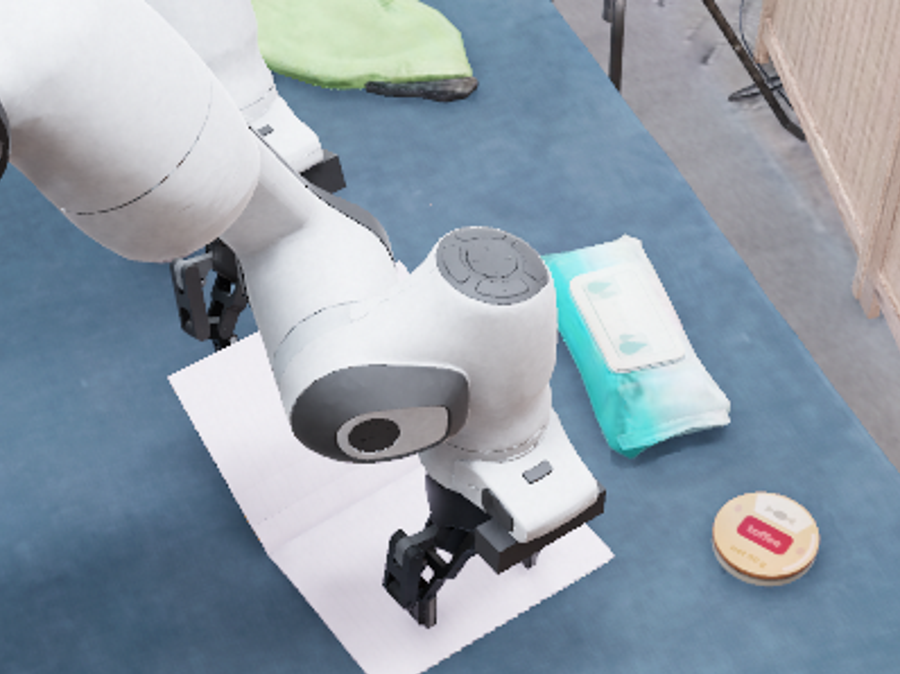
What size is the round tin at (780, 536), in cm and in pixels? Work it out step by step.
Physical span ≈ 7.9 cm
Edge pixels: (712, 536), (818, 536)
Span in pixels = 818 - 712 = 106 px
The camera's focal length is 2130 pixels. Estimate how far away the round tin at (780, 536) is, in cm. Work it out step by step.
Depth = focal length * physical span / span in pixels = 2130 * 7.9 / 106 = 158.7 cm
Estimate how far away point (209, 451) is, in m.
1.565
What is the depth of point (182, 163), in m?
1.095
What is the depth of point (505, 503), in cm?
136.5
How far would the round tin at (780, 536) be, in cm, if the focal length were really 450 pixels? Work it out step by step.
Depth = focal length * physical span / span in pixels = 450 * 7.9 / 106 = 33.5 cm
